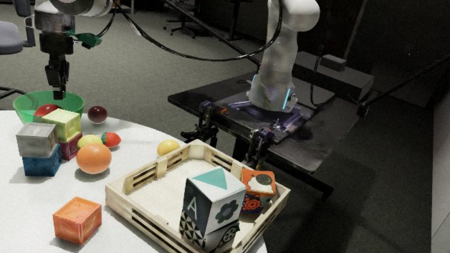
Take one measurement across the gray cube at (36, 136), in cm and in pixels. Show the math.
Real span: about 7.3 cm
Edge pixels: (36, 156), (37, 123)
Apparent span = sqrt((37 - 36)^2 + (156 - 123)^2) = 33 px
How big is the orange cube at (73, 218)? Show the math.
Real span: about 8.2 cm
Edge pixels: (55, 212), (98, 227)
Apparent span = sqrt((98 - 55)^2 + (227 - 212)^2) = 46 px
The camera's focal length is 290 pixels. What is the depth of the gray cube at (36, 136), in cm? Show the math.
Distance from the camera = focal length * real span / apparent span = 290 * 7.3 / 33 = 64.2 cm
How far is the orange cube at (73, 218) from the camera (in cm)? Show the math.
Distance from the camera = focal length * real span / apparent span = 290 * 8.2 / 46 = 51.7 cm
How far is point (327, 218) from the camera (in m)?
1.82
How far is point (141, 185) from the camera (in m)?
0.68
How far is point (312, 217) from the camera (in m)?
1.80
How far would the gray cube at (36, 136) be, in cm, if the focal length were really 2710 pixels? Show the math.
Distance from the camera = focal length * real span / apparent span = 2710 * 7.3 / 33 = 599.5 cm
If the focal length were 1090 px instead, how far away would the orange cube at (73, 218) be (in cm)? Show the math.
Distance from the camera = focal length * real span / apparent span = 1090 * 8.2 / 46 = 194.3 cm
